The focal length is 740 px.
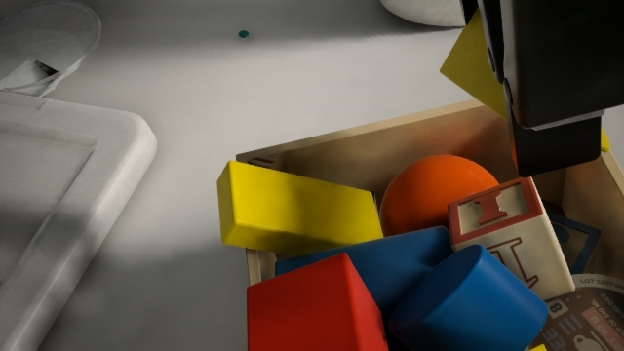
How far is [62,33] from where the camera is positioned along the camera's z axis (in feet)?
1.506

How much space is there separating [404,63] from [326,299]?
21.0cm

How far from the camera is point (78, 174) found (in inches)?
14.15

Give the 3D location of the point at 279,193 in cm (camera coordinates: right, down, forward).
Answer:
(-1.1, 0.6, 25.9)

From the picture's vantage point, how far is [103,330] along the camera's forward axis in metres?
0.317

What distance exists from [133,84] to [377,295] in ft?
0.779

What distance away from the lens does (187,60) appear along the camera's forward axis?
0.425 m

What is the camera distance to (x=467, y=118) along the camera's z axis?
0.284 metres

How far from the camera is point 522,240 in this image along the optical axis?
22.7 centimetres

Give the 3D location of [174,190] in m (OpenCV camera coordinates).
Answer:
(-0.068, 0.007, 0.362)

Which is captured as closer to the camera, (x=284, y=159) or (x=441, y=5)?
(x=284, y=159)

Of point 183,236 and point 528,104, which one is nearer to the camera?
point 528,104

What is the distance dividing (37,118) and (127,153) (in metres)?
0.064

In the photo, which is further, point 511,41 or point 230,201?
point 230,201

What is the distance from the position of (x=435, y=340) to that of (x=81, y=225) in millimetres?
187

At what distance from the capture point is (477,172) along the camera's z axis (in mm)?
274

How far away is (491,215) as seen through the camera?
9.25 inches
